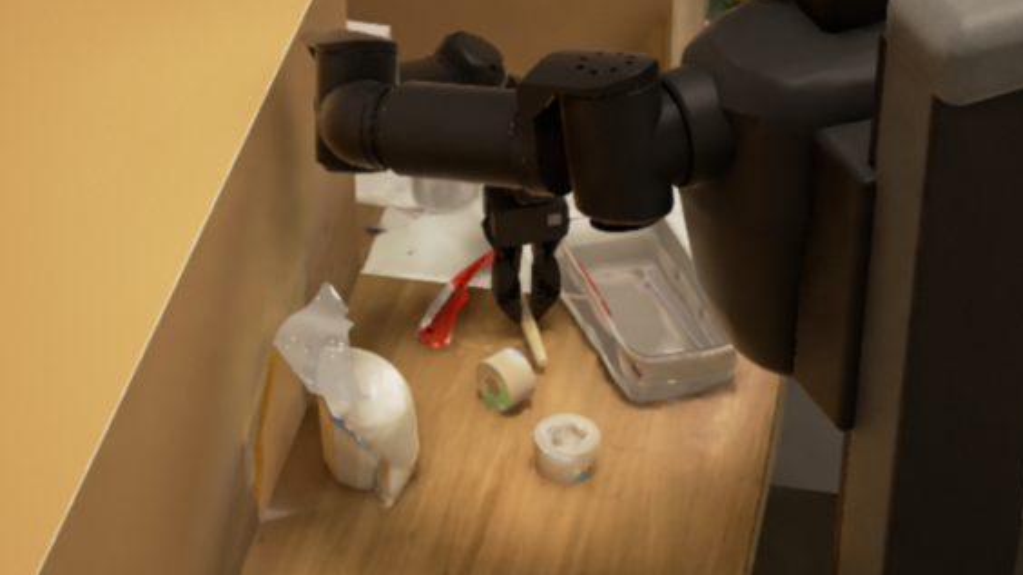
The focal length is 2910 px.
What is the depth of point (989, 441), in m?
2.557
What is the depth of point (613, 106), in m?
2.416
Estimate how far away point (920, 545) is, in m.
2.601
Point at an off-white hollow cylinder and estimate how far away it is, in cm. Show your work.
Location: (497, 378)
Endpoints: (492, 355), (518, 402)
Size in the image = √((518 − 492)² + (402 − 355)²) = 54 px
Real size ≈ 5.5 cm
Distance from the camera = focal length × real size ÷ size in the image = 2910 × 5.5 ÷ 54 = 296.4 cm
